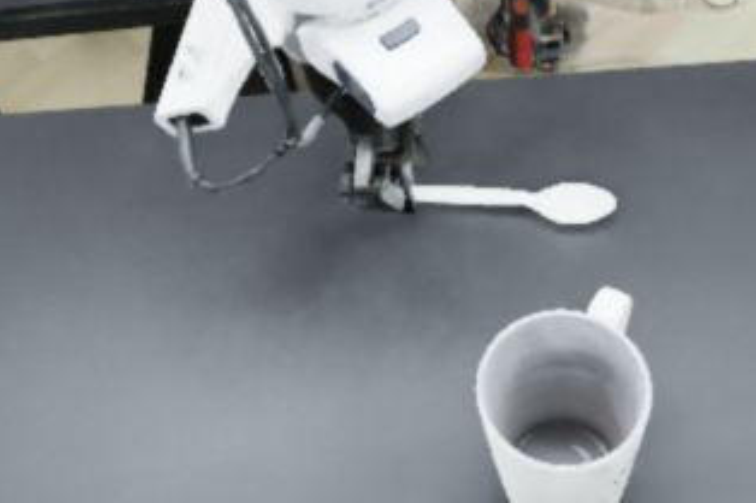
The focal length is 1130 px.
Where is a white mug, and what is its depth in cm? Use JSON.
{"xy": [579, 419], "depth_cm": 66.4}
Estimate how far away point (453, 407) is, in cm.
69.0
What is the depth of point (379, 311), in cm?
73.4
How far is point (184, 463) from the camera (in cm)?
69.5
